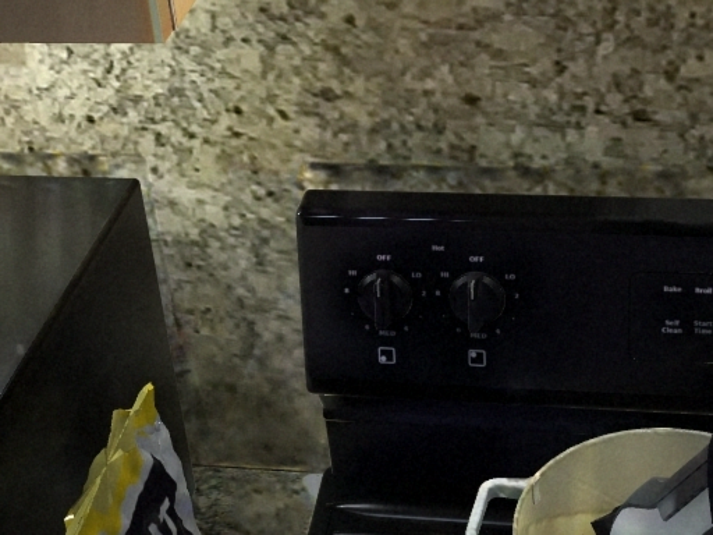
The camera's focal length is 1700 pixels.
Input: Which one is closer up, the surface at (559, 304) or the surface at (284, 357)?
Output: the surface at (559, 304)
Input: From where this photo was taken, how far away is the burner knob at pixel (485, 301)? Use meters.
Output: 1.31 metres
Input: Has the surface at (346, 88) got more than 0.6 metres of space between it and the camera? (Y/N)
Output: Y
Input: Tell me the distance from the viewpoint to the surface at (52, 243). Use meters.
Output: 1.31 metres
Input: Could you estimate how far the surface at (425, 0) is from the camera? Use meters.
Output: 1.31 metres
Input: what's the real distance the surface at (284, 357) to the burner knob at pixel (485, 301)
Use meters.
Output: 0.28 metres
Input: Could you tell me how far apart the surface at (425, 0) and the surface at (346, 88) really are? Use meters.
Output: 0.10 metres
